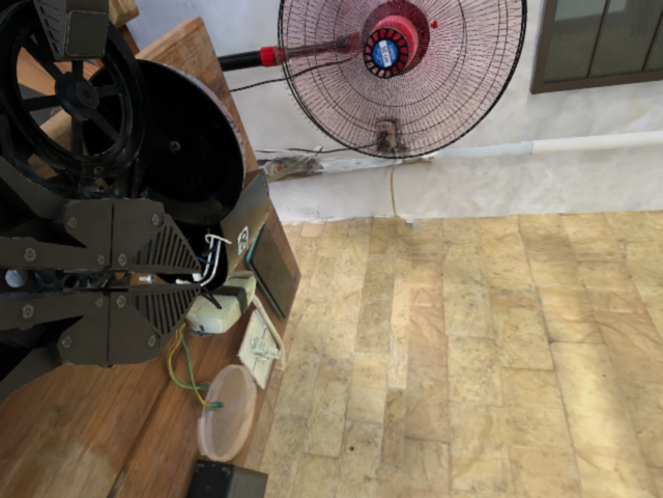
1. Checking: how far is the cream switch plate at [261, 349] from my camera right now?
543mm.
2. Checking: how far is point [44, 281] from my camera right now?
182mm.
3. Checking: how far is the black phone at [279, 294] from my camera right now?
636mm.
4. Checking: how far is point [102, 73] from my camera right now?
259mm.
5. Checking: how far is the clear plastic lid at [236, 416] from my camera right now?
460mm.
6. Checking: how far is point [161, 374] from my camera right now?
376mm.
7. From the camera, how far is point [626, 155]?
1283mm.
